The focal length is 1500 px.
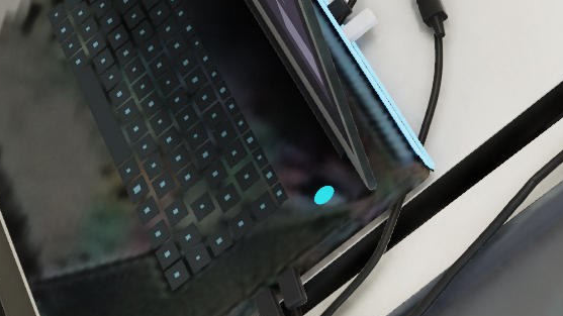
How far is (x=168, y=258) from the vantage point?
3.360ft

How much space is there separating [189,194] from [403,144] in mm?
165

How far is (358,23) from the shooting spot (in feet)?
3.36

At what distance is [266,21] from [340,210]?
161mm

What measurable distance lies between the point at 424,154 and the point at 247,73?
15.6 cm

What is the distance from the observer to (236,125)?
1.04 m

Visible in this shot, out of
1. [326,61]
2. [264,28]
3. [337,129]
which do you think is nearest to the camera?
[326,61]

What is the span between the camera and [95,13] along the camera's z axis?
3.820 feet

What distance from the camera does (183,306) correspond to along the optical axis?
1001mm

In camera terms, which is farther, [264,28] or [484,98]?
[264,28]

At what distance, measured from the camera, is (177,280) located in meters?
1.01

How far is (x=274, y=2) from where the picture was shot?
36.76 inches

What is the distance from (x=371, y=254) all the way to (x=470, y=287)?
0.09 meters

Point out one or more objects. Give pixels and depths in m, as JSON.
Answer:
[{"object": "black cable", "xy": [436, 295], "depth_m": 0.908}, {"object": "black laptop", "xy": [151, 40], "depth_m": 1.118}]

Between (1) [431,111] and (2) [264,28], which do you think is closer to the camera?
(1) [431,111]

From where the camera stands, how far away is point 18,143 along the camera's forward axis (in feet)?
3.78

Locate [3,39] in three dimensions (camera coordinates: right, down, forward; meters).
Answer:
(-0.225, -0.096, 1.210)

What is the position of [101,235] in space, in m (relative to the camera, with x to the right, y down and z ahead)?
(-0.128, 0.055, 1.066)
